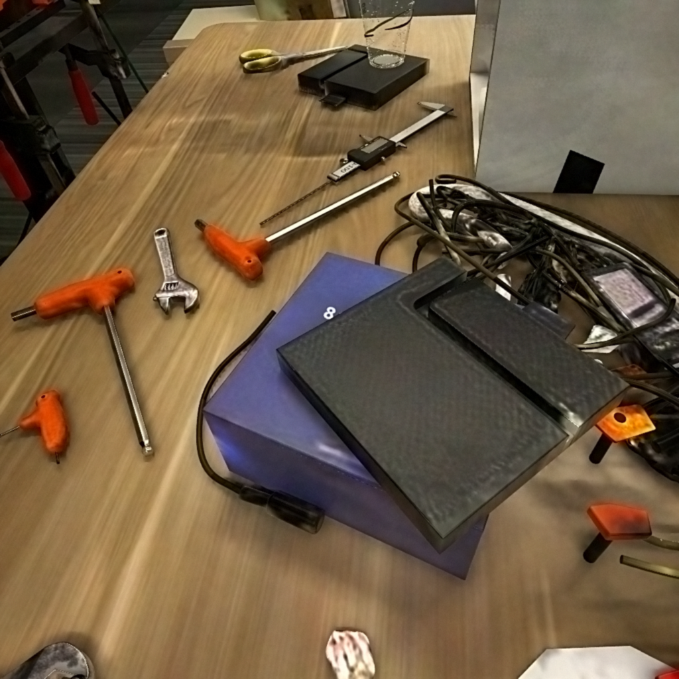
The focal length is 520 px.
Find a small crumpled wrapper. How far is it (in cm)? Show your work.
Pixel: (340, 655)
Endpoints: (326, 654), (371, 654)
Size in pixels = 371 - 326 = 45 px
Actual size ≈ 2.6 cm
Depth = focal length · actual size / size in pixels = 520 · 2.6 / 45 = 30.0 cm
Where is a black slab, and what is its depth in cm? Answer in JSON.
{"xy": [432, 437], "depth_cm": 28.0}
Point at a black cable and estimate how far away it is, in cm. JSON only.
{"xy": [291, 511], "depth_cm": 34.6}
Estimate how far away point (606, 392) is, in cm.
29.2
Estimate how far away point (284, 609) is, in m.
0.32
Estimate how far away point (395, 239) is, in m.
0.56
